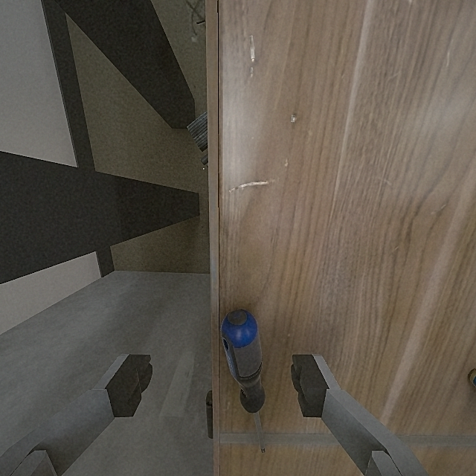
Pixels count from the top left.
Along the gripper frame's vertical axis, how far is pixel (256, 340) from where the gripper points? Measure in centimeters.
down: 2.7 centimeters

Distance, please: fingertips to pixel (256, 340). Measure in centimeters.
5.3 centimeters

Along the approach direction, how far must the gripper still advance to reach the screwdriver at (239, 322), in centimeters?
4.0 centimeters

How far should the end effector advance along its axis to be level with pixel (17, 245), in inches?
4.0 inches

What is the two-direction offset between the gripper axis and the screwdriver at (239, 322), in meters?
right: 0.010 meters and down: 0.011 meters

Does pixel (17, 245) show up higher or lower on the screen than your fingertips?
higher

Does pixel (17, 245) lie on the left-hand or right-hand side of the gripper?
left

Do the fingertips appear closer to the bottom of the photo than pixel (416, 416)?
no

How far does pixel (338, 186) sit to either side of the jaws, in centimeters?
right: 9.2 centimeters

